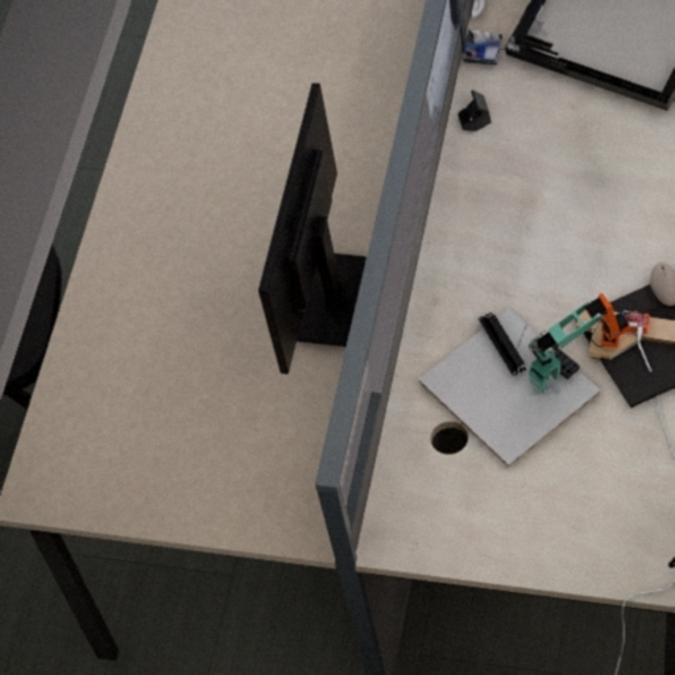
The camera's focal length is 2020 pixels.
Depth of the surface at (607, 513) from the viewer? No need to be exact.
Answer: About 14 ft.
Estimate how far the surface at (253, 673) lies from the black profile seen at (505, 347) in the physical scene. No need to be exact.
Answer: About 4 ft.
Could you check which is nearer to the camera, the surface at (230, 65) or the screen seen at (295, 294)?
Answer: The screen seen at (295, 294).
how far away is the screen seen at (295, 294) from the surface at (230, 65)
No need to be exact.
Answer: About 3 ft.
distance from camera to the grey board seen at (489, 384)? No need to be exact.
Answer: About 14 ft.
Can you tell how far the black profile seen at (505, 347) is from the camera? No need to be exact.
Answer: About 14 ft.
